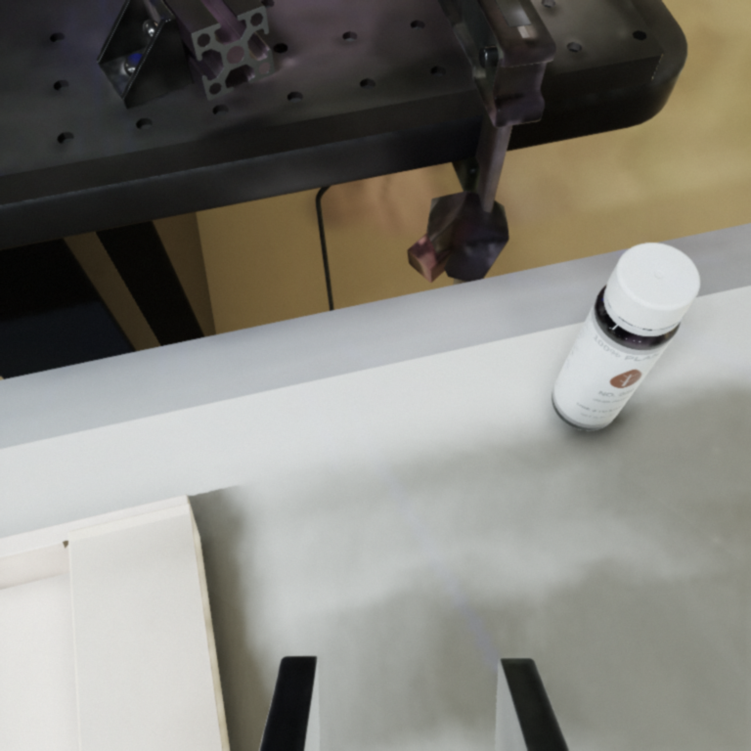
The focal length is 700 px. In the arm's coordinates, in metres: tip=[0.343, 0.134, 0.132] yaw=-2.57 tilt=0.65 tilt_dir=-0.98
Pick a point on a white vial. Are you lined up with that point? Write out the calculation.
White vial: at (608, 359)
Going straight down, the gripper lands at: (399, 710)
Offset right in the image ≈ 0.061 m
Offset up in the image ≈ 0.091 m
Image right, in the arm's axes = (cos(yaw), sin(yaw)) = (cos(-2.57), sin(-2.57)) = (-0.841, -0.541)
Image up, in the arm's axes = (-sin(yaw), cos(yaw)) = (0.541, -0.841)
Move = offset right * image right + offset up * image up = 0.061 * (-0.841, -0.541) + 0.091 * (0.541, -0.841) = (-0.002, -0.110) m
New position = tip + move = (0.343, 0.134) + (-0.002, -0.110) = (0.341, 0.024) m
Distance to move = sqrt((-0.002)^2 + (-0.110)^2) = 0.110 m
Lined up (within 0.02 m)? 0.110 >= 0.02, so no
